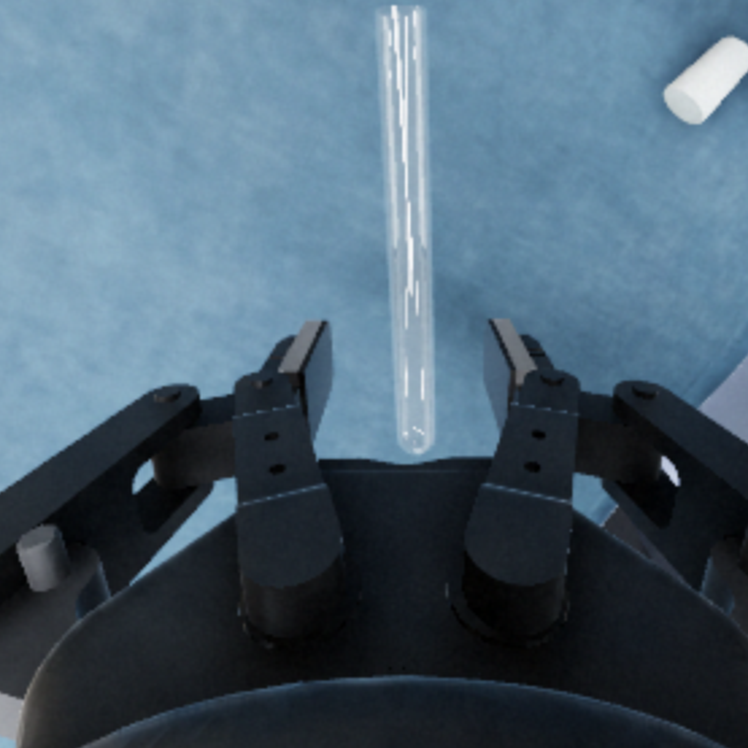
For the TCP to aim directly at the glass test tube seen at (417,371), the required in-plane correction is 0.004 m to the right and 0.040 m down.
From the fingertips, the distance to the white stopper seen at (727,63) comes to 0.165 m.
The straight-line distance between the gripper tips and point (465,419) is 0.122 m.
For the fingertips to be even with the glass test tube seen at (417,371), the arm must advance 0.068 m.
